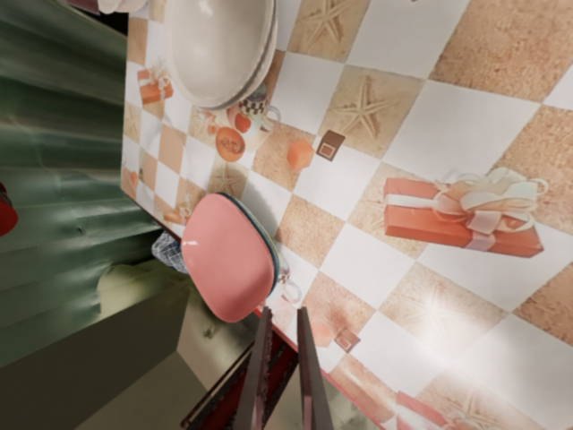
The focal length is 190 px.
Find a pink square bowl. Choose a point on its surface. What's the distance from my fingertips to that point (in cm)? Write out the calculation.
Where the fingertips would meet: pixel (284, 320), depth: about 13.1 cm
Pink square bowl: pixel (212, 236), depth: about 27.5 cm
Ahead = object depth - fingertip depth = 27.5 - 13.1 = 14.4 cm
Right of the fingertips: about -10.7 cm
Down from the fingertips: about -4.2 cm
Straight-line distance = sqrt(ahead^2 + right^2 + down^2) = sqrt(14.4^2 + (-10.7)^2 + (-4.2)^2) = 18.4 cm
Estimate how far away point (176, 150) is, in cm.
30.9
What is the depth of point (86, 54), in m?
0.525
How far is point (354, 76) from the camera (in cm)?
16.6
